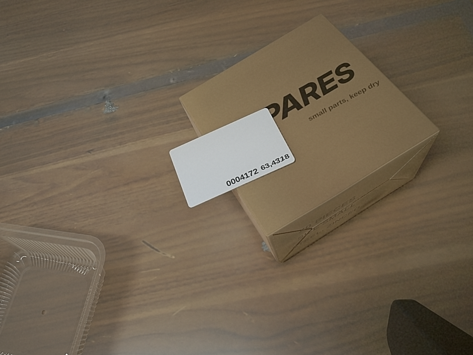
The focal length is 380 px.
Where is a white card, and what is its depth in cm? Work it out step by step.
Location: (215, 155)
Opposite edges: (179, 179), (281, 134)
Size in pixels = sqrt((281 - 179)^2 + (179 - 134)^2) = 111 px
Real size ≈ 8.7 cm
Distance = focal length * real size / size in pixels = 380 * 8.7 / 111 = 29.8 cm
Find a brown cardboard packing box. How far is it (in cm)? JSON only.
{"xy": [304, 198], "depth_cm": 27.2}
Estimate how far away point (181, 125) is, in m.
0.418
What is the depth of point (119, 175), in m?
0.404
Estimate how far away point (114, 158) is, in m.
0.414
